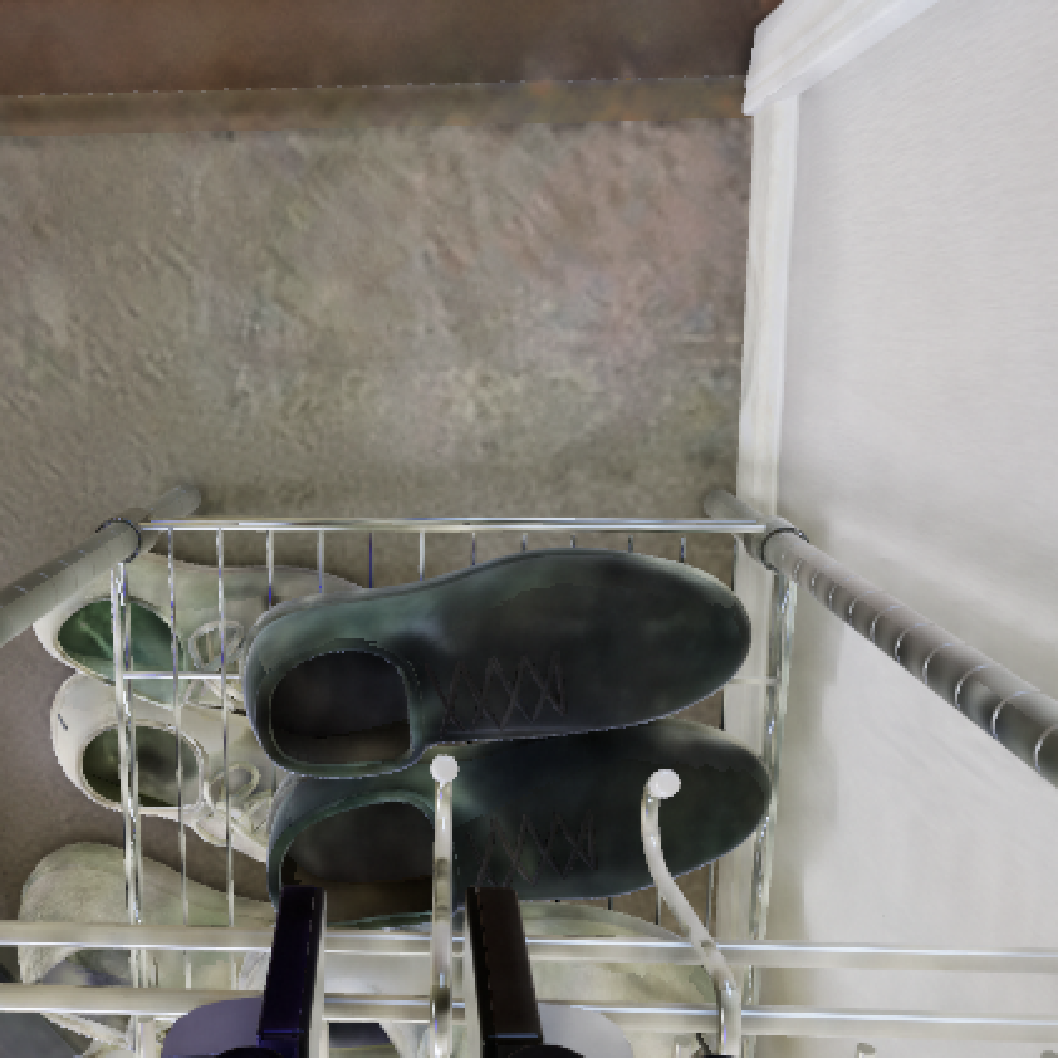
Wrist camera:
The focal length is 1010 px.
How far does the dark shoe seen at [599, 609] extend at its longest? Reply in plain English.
It measures roughly 273 mm.
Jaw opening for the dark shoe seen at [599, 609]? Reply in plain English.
That'd be about 99 mm.
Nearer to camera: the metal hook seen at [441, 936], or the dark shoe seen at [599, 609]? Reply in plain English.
The metal hook, by the look of it.
